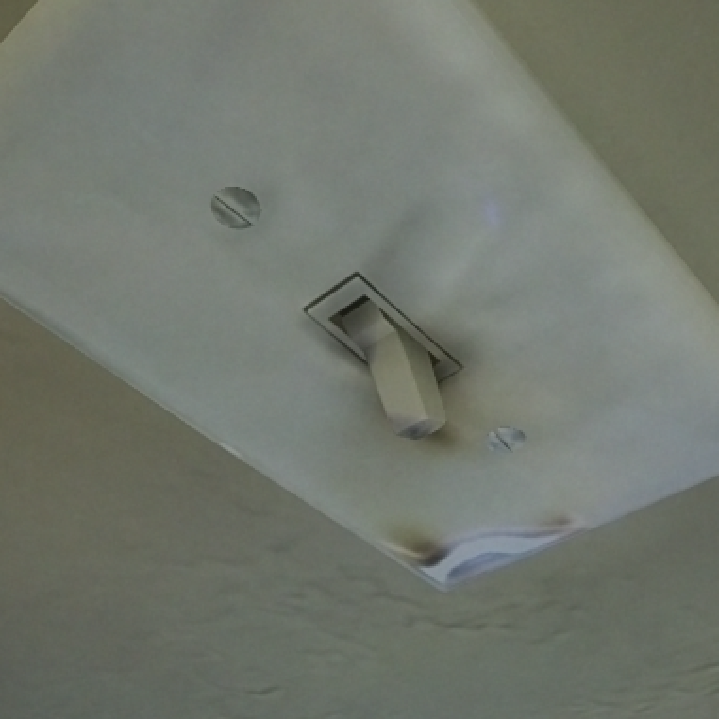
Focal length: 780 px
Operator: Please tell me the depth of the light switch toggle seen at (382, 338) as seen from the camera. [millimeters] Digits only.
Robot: 115
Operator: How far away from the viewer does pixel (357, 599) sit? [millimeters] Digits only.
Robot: 180
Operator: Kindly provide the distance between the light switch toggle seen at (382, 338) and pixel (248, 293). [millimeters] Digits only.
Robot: 20
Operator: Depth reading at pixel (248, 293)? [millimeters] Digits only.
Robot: 112
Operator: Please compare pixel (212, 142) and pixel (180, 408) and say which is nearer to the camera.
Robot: pixel (212, 142)
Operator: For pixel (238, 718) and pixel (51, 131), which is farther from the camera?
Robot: pixel (238, 718)
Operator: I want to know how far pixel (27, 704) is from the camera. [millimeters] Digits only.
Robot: 227
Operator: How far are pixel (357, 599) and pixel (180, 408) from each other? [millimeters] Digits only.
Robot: 74
